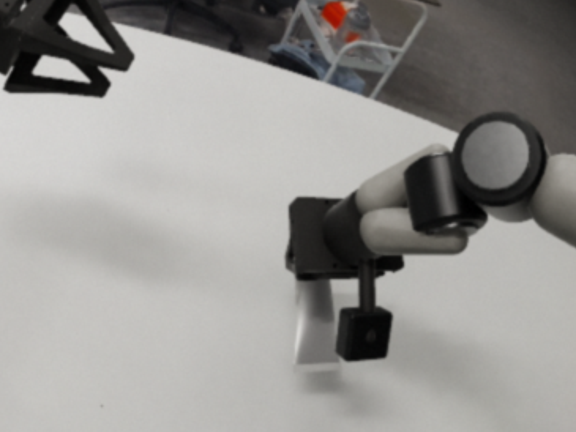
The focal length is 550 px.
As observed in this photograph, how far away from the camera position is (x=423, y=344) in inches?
25.89

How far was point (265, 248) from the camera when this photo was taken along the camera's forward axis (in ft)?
2.138

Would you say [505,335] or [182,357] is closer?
[182,357]

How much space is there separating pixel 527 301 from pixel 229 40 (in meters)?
1.880

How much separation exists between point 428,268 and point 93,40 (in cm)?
59.3

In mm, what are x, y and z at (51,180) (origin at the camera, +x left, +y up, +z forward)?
(274, 47, 594)

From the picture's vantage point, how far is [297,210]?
0.461 meters

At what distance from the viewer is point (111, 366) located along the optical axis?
0.496 meters

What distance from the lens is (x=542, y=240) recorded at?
2.935 feet

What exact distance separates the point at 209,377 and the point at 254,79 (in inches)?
19.24

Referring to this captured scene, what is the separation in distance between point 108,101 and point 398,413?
0.542m

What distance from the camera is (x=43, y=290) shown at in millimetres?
514

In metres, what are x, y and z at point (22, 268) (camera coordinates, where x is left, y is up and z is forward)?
(0.275, -0.050, 0.519)

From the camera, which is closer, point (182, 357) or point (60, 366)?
point (60, 366)

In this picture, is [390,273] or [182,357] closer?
[182,357]

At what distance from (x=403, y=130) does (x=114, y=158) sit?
0.490m

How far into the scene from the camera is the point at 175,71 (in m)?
0.783

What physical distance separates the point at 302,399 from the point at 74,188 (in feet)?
1.152

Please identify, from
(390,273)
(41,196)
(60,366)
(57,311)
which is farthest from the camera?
(390,273)

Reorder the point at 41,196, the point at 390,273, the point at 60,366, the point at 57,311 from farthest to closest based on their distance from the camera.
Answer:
the point at 390,273, the point at 41,196, the point at 57,311, the point at 60,366

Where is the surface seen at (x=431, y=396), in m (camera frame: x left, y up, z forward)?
(-0.175, -0.214, 0.616)

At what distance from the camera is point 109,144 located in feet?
2.157

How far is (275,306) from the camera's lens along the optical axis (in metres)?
0.608
